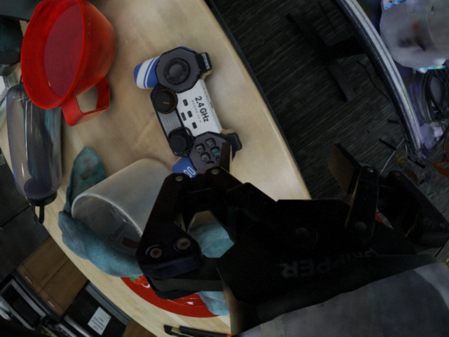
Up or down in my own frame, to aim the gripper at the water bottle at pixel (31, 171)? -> In the tool frame, pointing straight at the water bottle at pixel (31, 171) requires the gripper to move down.
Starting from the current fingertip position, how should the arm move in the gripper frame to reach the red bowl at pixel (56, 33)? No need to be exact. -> Getting the fingertips onto the red bowl at pixel (56, 33) requires moving 28 centimeters left, 13 centimeters up and 9 centimeters forward.
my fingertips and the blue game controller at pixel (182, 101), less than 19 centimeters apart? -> yes
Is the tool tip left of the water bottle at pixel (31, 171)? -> no
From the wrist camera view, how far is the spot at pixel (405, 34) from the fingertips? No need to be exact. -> Measured from the fingertips, the spot at pixel (405, 34) is 36 centimeters away.
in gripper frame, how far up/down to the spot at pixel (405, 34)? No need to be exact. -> The up/down move of the end effector in its own frame that lines it up with the spot at pixel (405, 34) is 14 centimeters up.
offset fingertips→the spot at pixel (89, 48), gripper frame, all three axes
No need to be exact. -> To bring the fingertips to the spot at pixel (89, 48), the gripper must move 18 centimeters left, 9 centimeters up and 5 centimeters forward.
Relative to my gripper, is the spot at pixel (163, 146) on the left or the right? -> To bring the tool in line with the spot at pixel (163, 146), nudge it left.
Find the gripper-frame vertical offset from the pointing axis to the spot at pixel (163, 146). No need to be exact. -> The TCP, moving up or down in the gripper frame to center on the spot at pixel (163, 146), needs to go 4 centimeters down.
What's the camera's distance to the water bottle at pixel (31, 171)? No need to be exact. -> The water bottle at pixel (31, 171) is at a depth of 22 centimeters.
